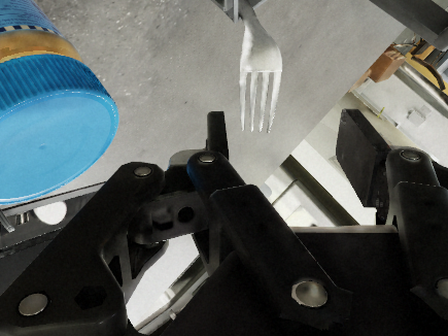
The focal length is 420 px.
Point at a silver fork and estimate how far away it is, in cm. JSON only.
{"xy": [256, 40], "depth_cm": 23.1}
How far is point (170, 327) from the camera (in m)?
0.075
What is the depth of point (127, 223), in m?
0.102
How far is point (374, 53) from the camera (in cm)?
107.6
